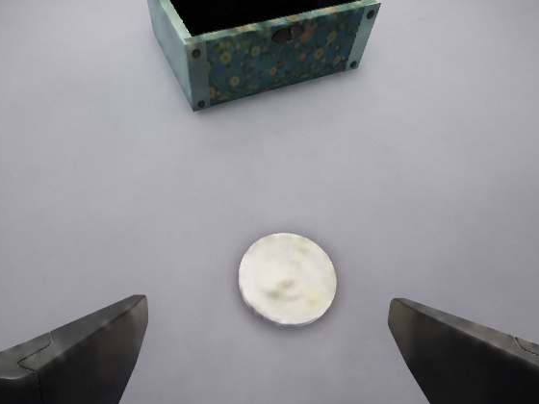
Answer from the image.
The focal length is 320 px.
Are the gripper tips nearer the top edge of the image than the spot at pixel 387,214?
no
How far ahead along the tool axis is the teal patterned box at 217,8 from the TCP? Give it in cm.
26.0
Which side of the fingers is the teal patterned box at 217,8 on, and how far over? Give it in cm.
left 3.0
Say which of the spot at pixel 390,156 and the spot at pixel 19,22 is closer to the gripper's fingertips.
spot at pixel 390,156
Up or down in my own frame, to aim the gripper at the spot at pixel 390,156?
up
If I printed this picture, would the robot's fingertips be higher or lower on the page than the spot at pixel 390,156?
lower
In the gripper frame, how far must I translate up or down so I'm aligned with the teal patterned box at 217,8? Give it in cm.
up 18.5
